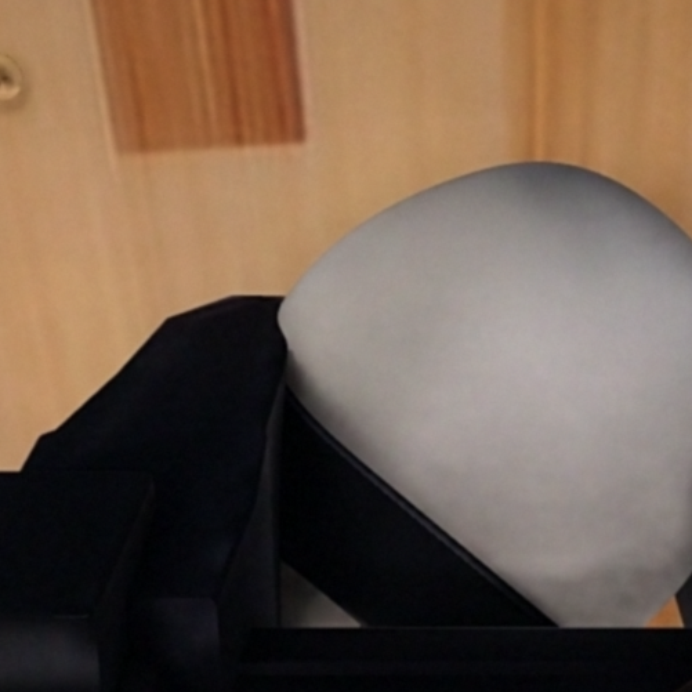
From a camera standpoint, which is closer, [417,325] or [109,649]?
[109,649]

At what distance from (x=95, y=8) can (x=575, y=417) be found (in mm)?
110

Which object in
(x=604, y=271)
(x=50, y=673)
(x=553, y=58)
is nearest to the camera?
(x=50, y=673)

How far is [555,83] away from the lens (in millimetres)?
154

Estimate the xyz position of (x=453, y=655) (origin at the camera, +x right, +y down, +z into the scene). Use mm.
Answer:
(6, 18, 63)

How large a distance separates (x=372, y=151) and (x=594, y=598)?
9.8cm

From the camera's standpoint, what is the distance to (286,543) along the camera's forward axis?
82 mm

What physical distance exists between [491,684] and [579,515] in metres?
0.015

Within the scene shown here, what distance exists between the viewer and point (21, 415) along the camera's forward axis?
182 millimetres

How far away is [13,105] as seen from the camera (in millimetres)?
159

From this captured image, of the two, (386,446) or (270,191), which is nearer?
(386,446)

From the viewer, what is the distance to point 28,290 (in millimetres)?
172

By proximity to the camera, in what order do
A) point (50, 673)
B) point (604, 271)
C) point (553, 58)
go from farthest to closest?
point (553, 58), point (604, 271), point (50, 673)

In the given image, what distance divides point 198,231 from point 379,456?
9.6 cm

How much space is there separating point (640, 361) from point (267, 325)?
33 mm

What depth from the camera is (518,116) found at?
0.512 feet

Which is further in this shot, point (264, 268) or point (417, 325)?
point (264, 268)

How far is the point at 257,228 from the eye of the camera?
16.6 centimetres

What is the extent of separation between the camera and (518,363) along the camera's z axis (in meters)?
0.074

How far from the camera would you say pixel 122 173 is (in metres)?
0.163

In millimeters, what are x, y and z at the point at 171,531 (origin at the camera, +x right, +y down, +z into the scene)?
(-10, 11, 62)

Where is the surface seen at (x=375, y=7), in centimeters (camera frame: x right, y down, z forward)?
(0.4, -5.0, 15.0)
